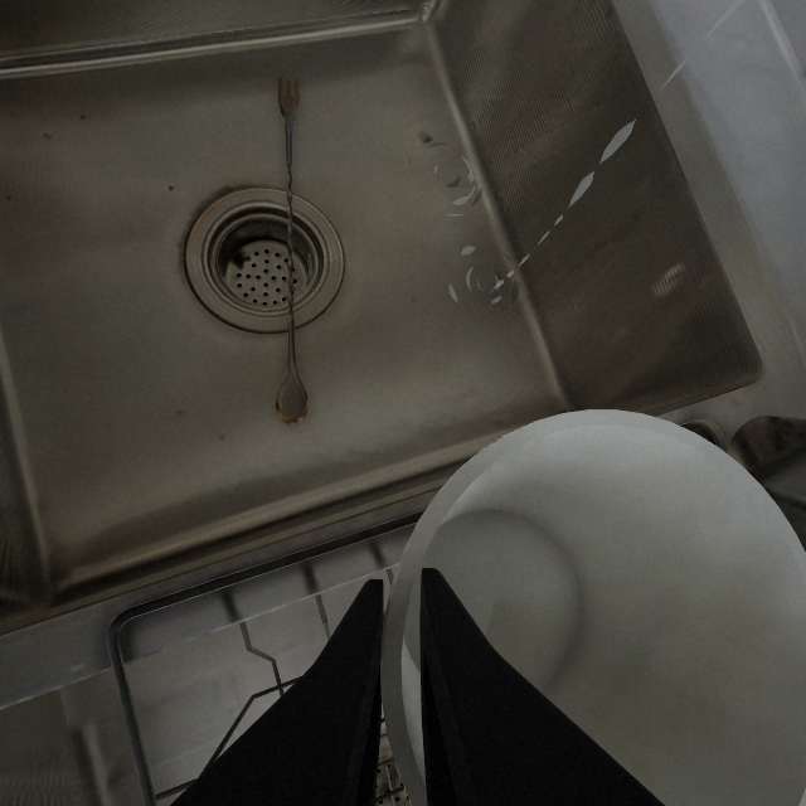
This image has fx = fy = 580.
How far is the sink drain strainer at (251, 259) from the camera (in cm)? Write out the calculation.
Actual size ≈ 6.6 cm
Opposite edges: (251, 215), (251, 306)
Size in the image = 306 − 215 = 91 px
Distance from the camera = focal length × actual size ÷ size in the image = 580 × 6.6 ÷ 91 = 42.1 cm
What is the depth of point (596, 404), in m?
0.410
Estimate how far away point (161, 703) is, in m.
0.348
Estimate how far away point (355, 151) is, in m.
0.440
